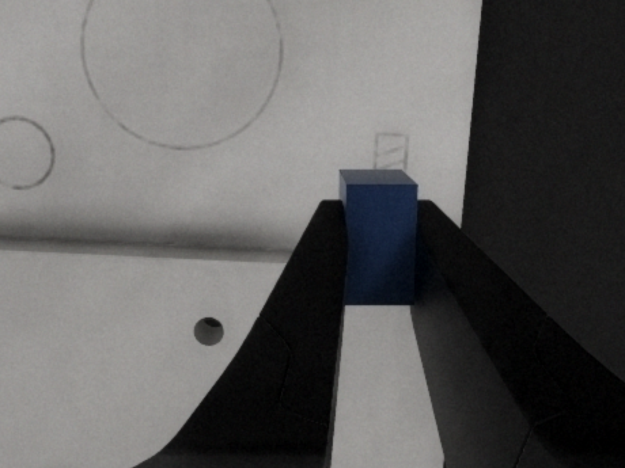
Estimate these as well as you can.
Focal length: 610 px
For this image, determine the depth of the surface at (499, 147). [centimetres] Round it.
19 cm.

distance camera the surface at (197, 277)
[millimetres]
183 mm.

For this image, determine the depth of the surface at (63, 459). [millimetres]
198 mm.

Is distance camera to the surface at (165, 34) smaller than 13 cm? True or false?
False.

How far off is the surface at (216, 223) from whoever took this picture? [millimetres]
193 mm.

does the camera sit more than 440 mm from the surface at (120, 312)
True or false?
False.

